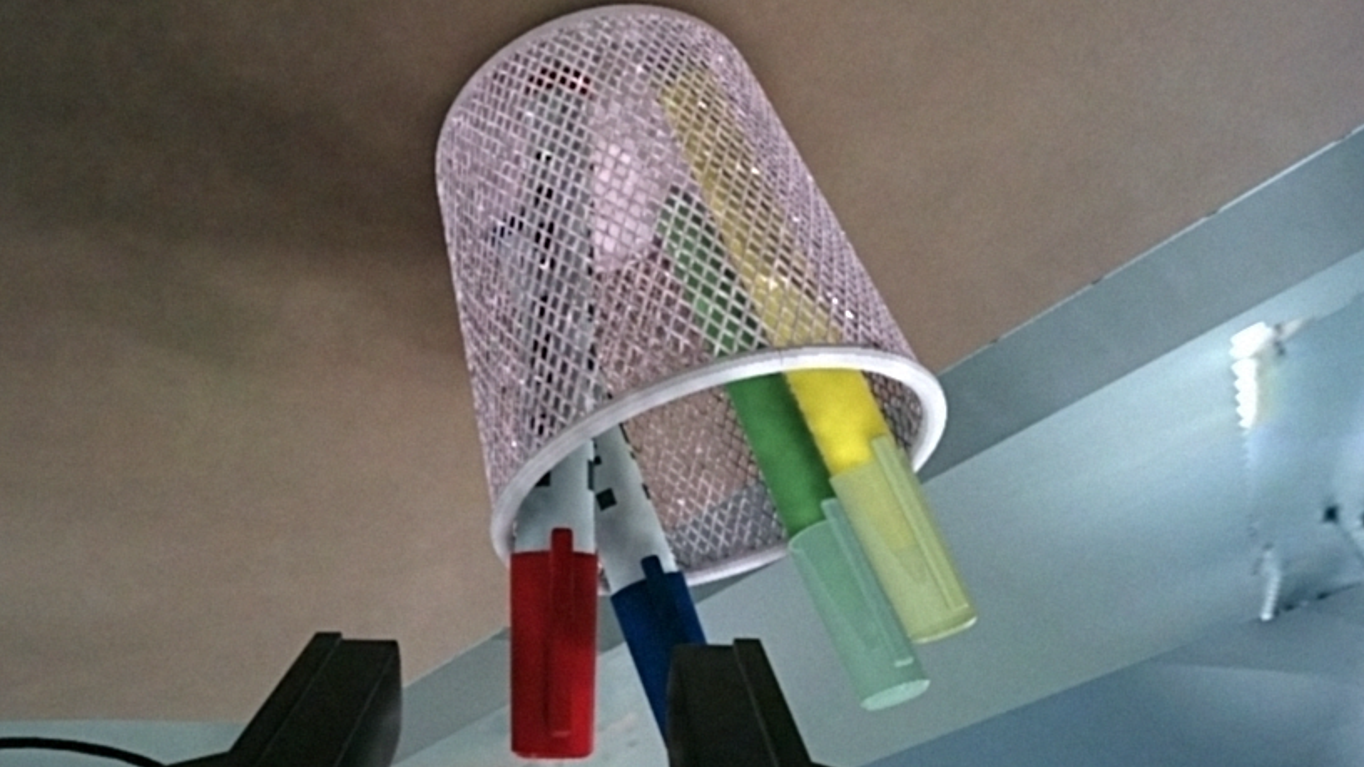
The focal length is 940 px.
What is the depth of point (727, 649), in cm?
16.1
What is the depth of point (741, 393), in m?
0.215
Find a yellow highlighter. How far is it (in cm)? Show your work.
Location: (858, 470)
Edges: (845, 514), (917, 478)
Size in the image = sqrt((917 - 845)^2 + (514 - 478)^2) = 80 px
Physical size: about 1.5 cm
Depth = focal length * physical size / size in the image = 940 * 1.5 / 80 = 17.6 cm
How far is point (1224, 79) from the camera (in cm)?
26.1
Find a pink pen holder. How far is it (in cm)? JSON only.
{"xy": [636, 157], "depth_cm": 17.1}
